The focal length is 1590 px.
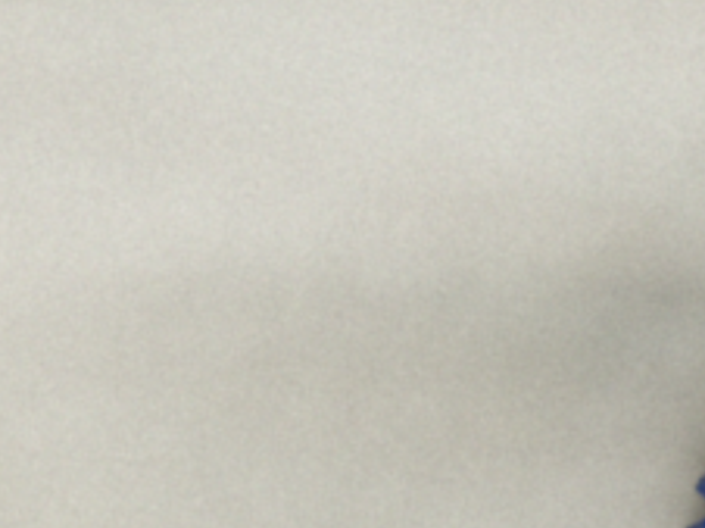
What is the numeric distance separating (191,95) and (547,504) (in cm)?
3.6

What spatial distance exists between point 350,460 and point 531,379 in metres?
0.013

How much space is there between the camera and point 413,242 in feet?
0.343

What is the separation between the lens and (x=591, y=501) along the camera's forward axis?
10.0 centimetres

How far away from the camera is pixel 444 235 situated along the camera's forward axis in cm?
10.5

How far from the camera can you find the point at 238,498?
102 mm

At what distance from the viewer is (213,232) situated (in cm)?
10.6

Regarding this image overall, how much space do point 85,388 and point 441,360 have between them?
0.076ft

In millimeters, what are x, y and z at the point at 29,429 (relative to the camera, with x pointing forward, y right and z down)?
(104, -21, 11)

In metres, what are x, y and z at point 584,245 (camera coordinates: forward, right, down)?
(0.104, 0.015, -0.001)

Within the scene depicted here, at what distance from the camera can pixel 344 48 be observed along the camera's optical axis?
0.108m

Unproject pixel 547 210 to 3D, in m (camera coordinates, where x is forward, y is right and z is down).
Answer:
(0.104, 0.013, -0.004)

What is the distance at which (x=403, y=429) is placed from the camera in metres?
0.102

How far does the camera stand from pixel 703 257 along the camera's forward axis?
0.103 m

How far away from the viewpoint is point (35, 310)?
0.106 m

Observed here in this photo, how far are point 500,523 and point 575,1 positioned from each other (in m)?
0.035
